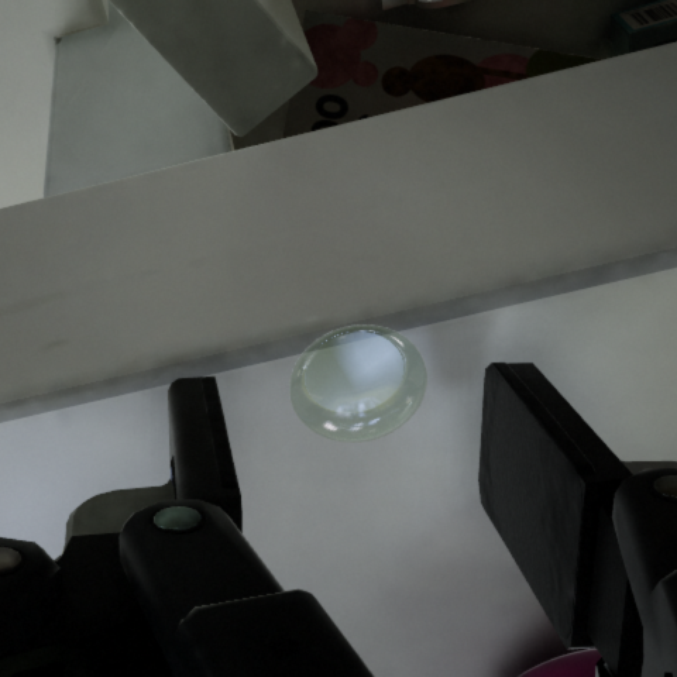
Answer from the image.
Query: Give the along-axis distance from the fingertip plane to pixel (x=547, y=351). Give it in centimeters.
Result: About 0.8 centimeters.
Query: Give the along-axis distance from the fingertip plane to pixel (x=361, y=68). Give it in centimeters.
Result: About 40.3 centimeters.
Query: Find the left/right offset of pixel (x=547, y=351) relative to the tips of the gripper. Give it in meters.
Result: Probably 0.030 meters to the right.
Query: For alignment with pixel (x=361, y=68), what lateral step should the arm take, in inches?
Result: 3.1 inches to the right, approximately.
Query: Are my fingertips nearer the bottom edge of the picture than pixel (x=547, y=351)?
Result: Yes.
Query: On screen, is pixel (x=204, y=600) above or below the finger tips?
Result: Pixel (x=204, y=600) appears below the finger tips in the image.
